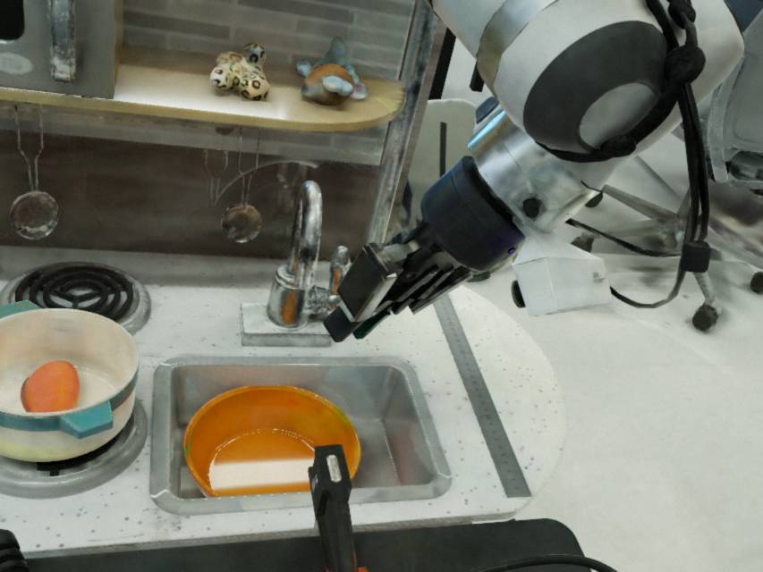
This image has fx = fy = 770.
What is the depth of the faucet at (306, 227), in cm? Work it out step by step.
Actual size ~ 9.5 cm
Opposite edges: (298, 288), (314, 181)
Size in the image = sqrt((314 - 298)**2 + (288 - 181)**2) = 108 px
Depth = focal length * actual size / size in the image = 770 * 9.5 / 108 = 67.7 cm
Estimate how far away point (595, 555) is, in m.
1.39
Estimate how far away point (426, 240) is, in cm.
52.9
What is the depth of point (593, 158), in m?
0.43
